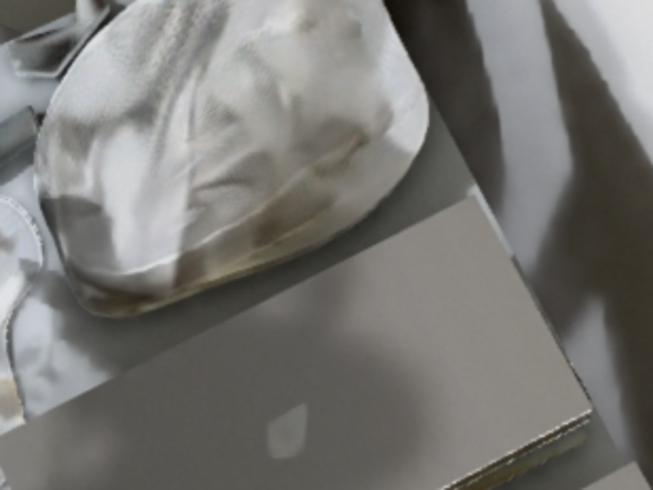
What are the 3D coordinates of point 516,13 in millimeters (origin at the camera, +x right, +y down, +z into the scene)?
(162, -197, 1309)

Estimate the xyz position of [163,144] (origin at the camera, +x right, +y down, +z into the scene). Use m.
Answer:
(-0.100, -0.062, 0.956)

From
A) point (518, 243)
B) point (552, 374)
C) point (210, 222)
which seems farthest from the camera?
point (518, 243)

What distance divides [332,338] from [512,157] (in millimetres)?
711

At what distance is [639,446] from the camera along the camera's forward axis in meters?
1.64

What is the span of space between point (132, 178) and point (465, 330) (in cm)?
22.6

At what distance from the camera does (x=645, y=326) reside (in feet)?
4.50

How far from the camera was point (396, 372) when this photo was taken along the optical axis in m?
0.91

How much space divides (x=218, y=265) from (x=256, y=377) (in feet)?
0.31

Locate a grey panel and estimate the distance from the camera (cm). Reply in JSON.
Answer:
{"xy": [260, 446], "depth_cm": 90.4}

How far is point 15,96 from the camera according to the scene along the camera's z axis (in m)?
1.06

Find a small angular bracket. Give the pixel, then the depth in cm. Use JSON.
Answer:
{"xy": [32, 51], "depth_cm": 104.8}

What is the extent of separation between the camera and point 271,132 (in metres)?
0.98

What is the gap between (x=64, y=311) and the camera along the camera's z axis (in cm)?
102.0

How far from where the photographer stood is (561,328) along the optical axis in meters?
1.75

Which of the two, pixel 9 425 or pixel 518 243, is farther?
pixel 518 243

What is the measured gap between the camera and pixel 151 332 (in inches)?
39.92

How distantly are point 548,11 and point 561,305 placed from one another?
21.60 inches

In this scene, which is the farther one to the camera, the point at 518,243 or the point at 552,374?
the point at 518,243
